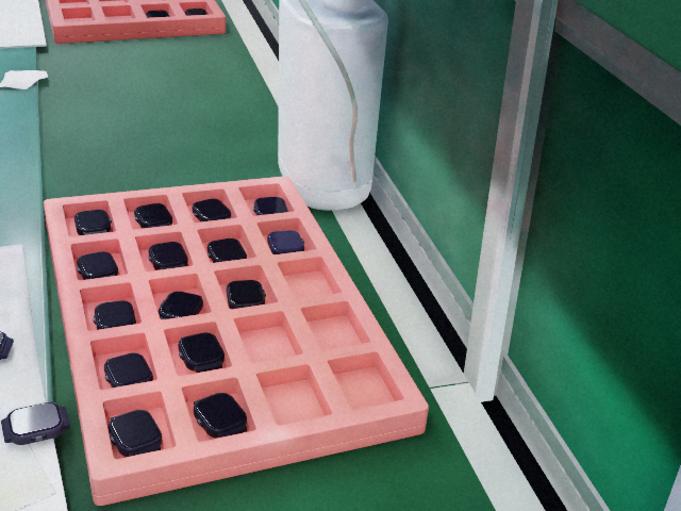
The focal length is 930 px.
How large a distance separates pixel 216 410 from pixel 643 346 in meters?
0.42

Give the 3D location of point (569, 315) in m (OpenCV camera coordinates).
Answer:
(0.213, 0.056, 0.864)

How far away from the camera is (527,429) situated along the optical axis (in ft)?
3.16

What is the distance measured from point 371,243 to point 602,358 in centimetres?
50.1

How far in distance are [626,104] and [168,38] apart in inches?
51.07

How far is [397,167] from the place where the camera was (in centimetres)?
128.3

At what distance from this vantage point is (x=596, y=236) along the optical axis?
80.6 centimetres

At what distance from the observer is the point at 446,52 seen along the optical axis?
3.538 feet

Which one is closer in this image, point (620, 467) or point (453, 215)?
point (620, 467)

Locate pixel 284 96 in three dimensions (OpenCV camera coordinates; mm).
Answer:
(-78, -223, 1302)

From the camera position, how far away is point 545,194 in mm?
886

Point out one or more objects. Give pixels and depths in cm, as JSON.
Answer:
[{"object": "black watch", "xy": [222, 408], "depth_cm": 93.8}]

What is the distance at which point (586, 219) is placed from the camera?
0.82m

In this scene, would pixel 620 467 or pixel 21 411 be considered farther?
pixel 21 411

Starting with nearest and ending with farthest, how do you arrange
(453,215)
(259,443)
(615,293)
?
(615,293) → (259,443) → (453,215)

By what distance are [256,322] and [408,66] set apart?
394 millimetres

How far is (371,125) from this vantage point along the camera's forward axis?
4.177ft

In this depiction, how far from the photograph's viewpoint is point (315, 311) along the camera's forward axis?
1.09 metres
